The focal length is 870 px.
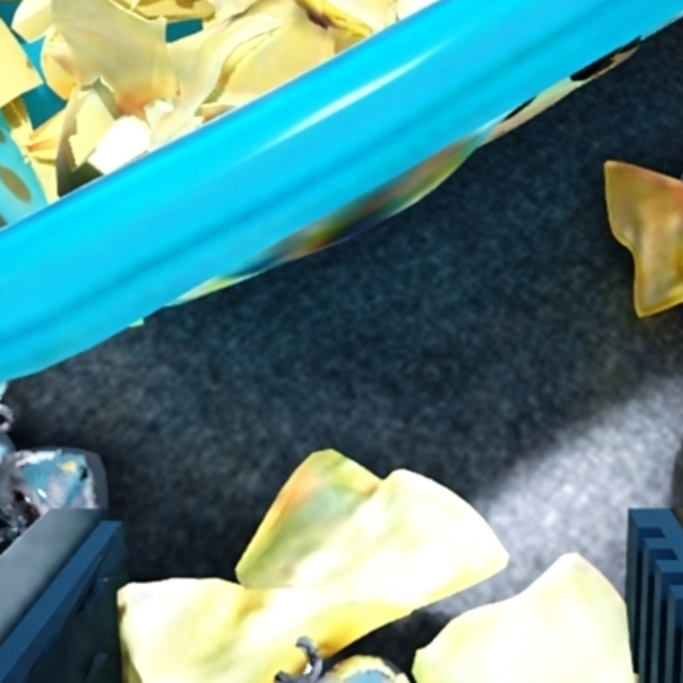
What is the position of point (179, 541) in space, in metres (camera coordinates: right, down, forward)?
(-0.023, 0.028, 0.130)

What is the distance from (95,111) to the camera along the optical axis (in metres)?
0.13

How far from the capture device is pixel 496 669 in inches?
3.54

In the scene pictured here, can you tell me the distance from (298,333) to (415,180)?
0.119 feet

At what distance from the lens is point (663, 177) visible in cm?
13.2

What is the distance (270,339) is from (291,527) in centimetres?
5.4

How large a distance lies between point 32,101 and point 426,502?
0.331ft

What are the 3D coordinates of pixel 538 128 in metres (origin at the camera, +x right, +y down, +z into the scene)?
(0.036, -0.039, 0.152)

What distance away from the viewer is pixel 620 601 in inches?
3.38

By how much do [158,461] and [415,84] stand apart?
0.08 metres

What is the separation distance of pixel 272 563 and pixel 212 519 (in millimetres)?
43

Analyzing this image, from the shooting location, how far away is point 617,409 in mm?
132

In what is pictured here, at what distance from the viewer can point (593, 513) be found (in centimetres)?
12.6

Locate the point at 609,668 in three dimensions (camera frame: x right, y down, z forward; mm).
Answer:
(26, 31, 84)

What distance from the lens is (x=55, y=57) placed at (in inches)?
5.13

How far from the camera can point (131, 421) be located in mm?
137

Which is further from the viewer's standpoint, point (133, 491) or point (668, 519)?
point (133, 491)

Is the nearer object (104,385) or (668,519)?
(668,519)

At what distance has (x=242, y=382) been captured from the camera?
13.8cm

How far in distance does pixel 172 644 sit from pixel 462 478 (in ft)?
0.19
